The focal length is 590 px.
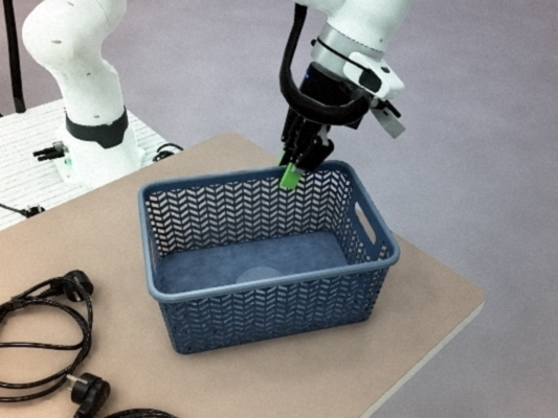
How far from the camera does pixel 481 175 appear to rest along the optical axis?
8.658 feet

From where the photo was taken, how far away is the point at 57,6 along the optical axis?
98.1cm

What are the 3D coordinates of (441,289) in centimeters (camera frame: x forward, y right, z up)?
(85.6, 23.6, -11.8)

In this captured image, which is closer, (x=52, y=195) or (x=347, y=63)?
(x=347, y=63)

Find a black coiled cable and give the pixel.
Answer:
(77, 289)

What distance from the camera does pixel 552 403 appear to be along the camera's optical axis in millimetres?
1743

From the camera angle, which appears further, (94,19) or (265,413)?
(94,19)

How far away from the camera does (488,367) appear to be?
1.839m

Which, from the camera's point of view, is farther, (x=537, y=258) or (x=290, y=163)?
(x=537, y=258)

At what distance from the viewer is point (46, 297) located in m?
0.803

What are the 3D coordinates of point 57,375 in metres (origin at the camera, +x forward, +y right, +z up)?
(0.714, -0.266, -0.200)

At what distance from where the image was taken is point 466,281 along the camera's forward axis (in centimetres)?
87.0

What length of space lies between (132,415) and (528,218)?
211.3 centimetres

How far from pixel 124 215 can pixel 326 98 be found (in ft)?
1.301

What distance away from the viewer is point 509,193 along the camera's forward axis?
253.7cm

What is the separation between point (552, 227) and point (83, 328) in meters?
2.104

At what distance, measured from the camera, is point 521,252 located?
7.387ft

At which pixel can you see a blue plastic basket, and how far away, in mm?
[308,280], 692 mm

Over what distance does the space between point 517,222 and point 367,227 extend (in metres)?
1.655
